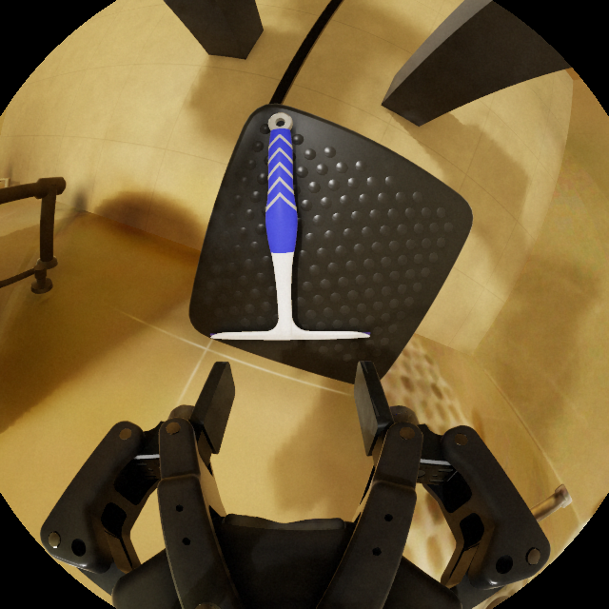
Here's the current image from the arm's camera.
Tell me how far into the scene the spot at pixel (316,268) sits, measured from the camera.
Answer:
25.9 centimetres.
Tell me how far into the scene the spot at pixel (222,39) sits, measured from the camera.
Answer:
34.8 centimetres.
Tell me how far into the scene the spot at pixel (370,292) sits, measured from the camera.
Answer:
27.0 centimetres.
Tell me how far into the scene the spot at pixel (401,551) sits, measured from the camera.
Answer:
3.0 centimetres.
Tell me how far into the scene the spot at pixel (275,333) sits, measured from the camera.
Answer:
26.7 centimetres.
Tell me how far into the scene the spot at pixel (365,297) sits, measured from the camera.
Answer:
27.4 centimetres.
